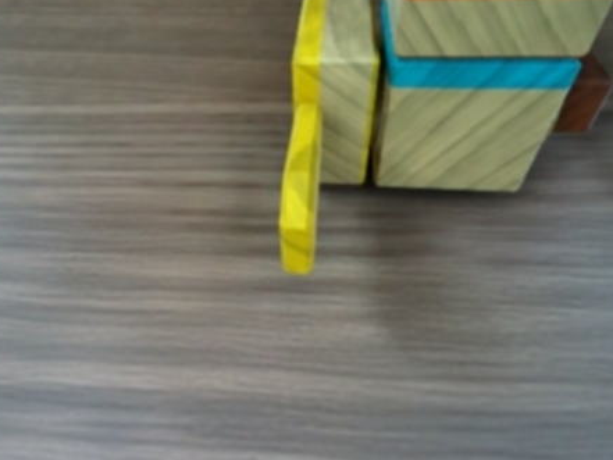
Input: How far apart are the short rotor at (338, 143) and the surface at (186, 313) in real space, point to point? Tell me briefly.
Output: Roughly 49 millimeters.
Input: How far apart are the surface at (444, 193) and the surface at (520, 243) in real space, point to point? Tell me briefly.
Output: Roughly 20 millimeters.
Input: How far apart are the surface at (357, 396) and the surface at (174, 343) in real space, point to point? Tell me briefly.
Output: Roughly 38 millimeters.
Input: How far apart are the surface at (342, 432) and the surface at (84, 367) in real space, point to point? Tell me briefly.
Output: Roughly 53 millimeters.
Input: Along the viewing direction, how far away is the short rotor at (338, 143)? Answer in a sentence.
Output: I'd say 92 millimeters.
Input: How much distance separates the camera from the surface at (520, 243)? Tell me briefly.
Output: Roughly 101 millimeters from the viewpoint.
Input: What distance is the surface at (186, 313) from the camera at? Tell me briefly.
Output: Roughly 93 millimeters from the viewpoint.
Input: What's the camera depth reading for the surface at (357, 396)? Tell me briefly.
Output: Estimated at 85 millimeters.
